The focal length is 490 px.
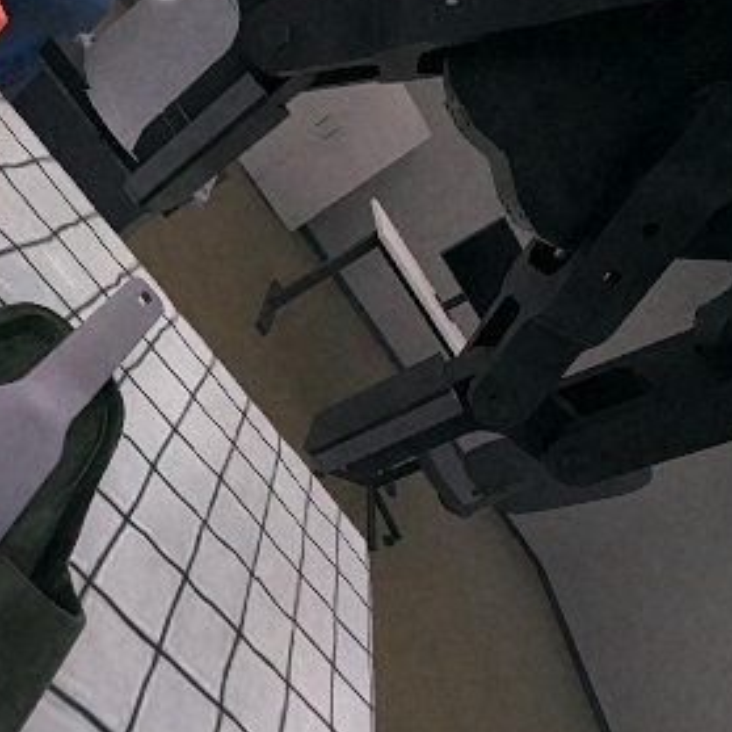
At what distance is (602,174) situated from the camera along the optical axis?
0.094 meters

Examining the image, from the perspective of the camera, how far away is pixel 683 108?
0.088 metres

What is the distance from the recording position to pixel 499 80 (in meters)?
0.089

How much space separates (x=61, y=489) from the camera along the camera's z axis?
187mm

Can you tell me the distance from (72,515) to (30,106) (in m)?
0.378

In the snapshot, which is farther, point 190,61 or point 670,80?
point 190,61

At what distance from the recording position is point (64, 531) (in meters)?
0.173

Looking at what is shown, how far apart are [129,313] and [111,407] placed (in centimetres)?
4.8

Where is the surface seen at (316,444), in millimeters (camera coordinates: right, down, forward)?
(-15, 18, 118)

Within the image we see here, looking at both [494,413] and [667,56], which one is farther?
[494,413]

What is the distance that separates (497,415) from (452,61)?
0.224 ft

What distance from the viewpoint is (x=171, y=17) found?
1.182ft

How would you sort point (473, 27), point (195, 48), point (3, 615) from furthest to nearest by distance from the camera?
point (195, 48) → point (3, 615) → point (473, 27)

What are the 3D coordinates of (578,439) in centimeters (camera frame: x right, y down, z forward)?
(3.9, 1.4, 11.1)

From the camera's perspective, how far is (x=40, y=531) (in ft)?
0.563

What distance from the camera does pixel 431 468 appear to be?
2031mm

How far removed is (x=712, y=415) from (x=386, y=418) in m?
0.058
